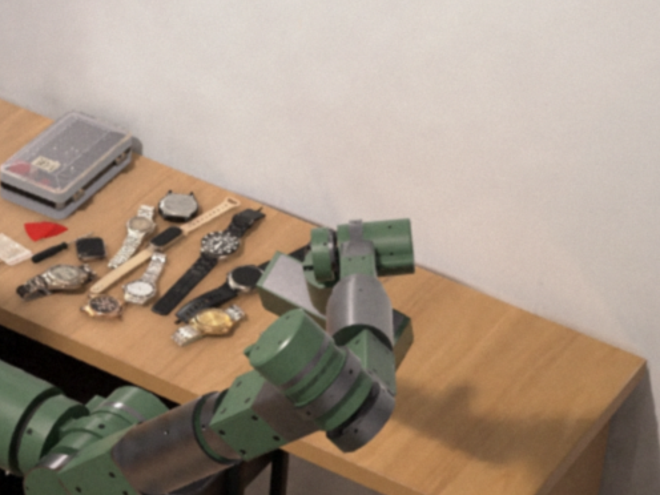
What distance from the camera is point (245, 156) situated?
319.7 cm

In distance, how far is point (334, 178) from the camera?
3138 mm

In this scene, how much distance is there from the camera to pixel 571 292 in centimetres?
303.1

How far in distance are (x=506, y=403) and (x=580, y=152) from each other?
0.291m

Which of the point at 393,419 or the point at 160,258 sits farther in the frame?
the point at 160,258

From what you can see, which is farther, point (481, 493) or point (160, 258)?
point (160, 258)

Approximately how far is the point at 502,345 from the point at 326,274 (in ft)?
1.883

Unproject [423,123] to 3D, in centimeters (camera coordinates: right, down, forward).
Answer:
(10.7, -14.2, 302.3)

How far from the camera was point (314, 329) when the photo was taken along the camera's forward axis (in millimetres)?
2166

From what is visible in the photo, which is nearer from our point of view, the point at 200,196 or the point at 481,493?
the point at 481,493

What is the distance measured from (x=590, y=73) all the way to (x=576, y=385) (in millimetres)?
360

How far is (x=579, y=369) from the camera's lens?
9.833 ft

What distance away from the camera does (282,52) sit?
308.4cm

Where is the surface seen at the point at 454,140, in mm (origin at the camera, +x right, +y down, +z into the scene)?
(142, -122, 3012)

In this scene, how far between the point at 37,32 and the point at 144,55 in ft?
0.518

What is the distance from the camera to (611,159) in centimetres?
290.8

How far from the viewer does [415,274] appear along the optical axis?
312.1cm
